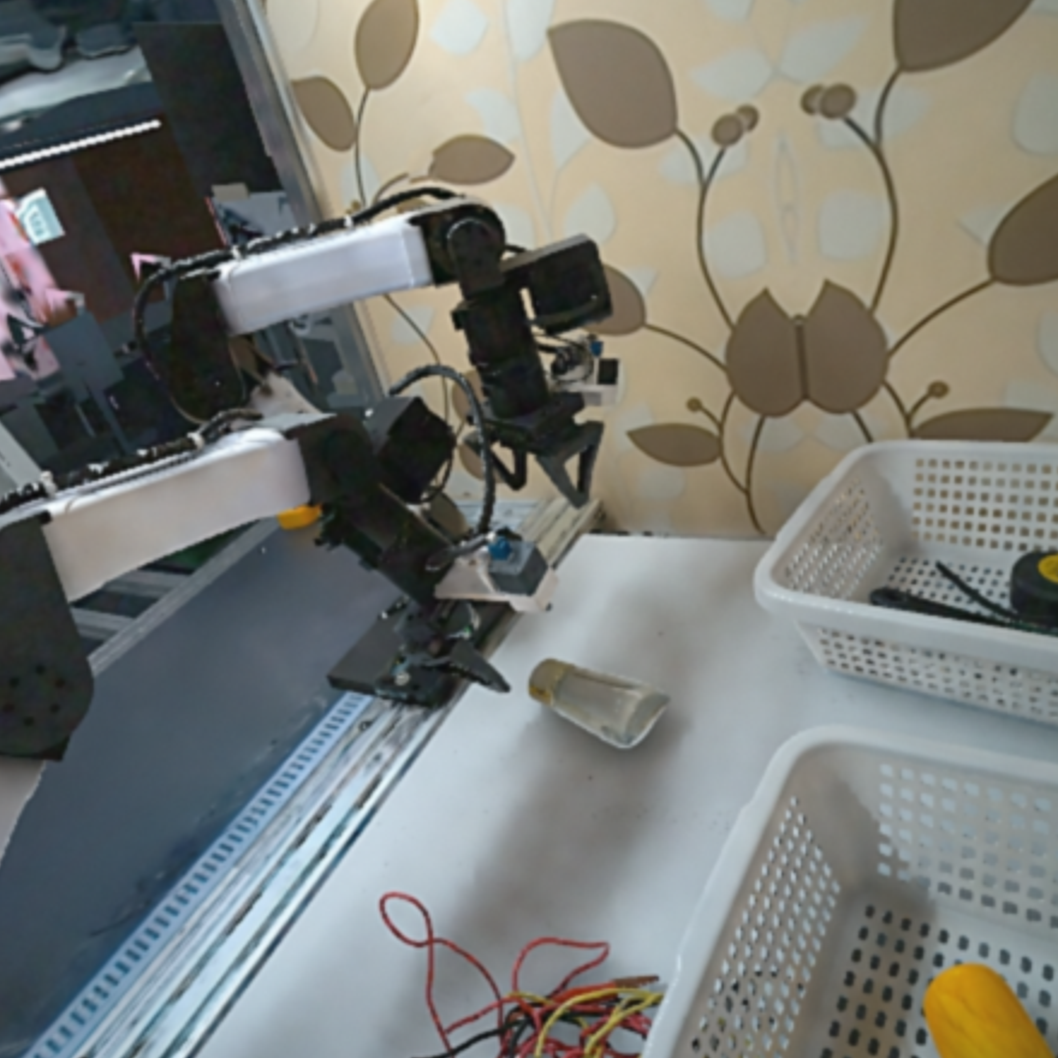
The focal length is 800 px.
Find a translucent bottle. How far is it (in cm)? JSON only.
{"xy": [587, 688], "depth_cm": 67.4}
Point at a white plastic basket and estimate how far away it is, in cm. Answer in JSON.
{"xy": [799, 770], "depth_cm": 47.3}
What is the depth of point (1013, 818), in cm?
51.3
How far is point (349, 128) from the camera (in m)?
0.94
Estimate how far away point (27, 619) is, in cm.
41.4
